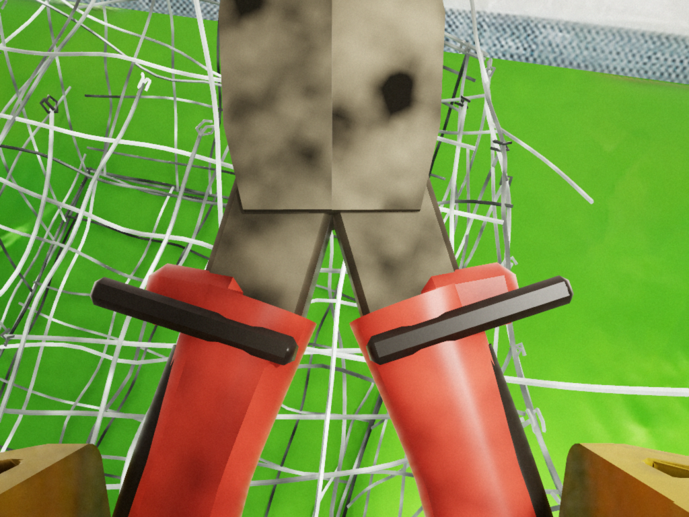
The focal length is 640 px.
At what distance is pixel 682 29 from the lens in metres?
0.653

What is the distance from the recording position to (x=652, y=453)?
2.62 inches

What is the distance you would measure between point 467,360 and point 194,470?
0.031m

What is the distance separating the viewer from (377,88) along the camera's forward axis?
0.074 meters

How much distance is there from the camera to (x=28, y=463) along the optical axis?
0.063 meters

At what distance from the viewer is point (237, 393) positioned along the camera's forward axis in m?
0.067

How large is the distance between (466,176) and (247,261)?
27.4 cm

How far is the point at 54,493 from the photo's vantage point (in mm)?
63

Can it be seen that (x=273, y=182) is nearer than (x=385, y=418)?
Yes

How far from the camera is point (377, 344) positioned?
2.65 inches

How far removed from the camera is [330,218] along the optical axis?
0.074 m

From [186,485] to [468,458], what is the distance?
29 mm

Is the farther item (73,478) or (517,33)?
(517,33)

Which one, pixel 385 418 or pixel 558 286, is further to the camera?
pixel 385 418

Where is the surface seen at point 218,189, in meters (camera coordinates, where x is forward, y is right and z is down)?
(0.254, -0.050, -0.027)

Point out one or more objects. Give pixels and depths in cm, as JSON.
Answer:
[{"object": "silver wire mesh", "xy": [4, 402], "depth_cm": 22.6}]

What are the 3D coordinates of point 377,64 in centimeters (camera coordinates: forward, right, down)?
(7.5, 0.4, -2.3)
